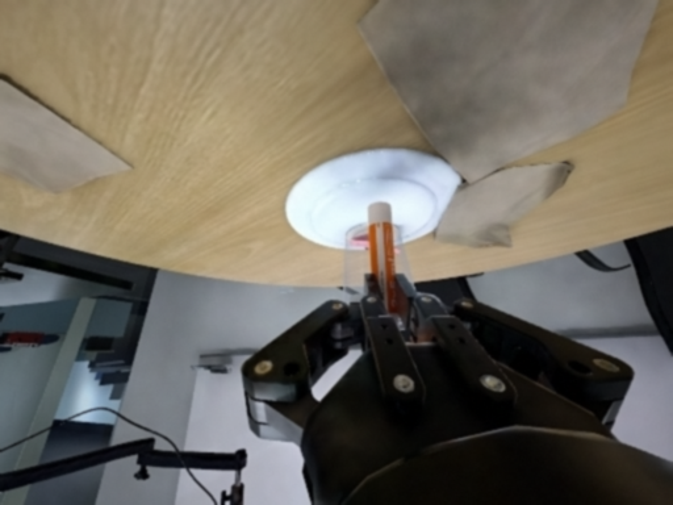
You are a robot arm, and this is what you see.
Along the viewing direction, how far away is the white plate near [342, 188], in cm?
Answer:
The depth is 21.2 cm.
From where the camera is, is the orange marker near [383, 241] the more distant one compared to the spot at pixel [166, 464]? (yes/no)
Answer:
no
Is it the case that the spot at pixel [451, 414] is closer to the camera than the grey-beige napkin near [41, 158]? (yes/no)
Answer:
yes
